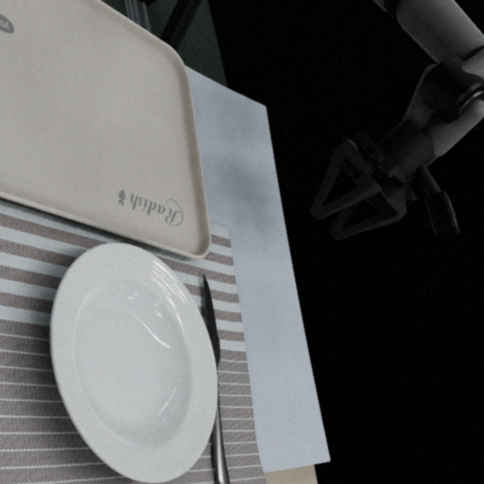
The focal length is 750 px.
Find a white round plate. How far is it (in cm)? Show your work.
Position in the image: (112, 364)
Edge pixels: (95, 246), (172, 479)
Apparent size = sqrt((172 - 95)^2 + (479 - 246)^2) = 245 px
Actual size: about 20.8 cm
Distance from the camera = focal length * actual size / apparent size = 750 * 20.8 / 245 = 63.7 cm
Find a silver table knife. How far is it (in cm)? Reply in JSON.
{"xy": [222, 467], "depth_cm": 74.6}
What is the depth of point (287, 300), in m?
0.966
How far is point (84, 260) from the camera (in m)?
0.621
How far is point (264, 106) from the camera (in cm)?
104.7
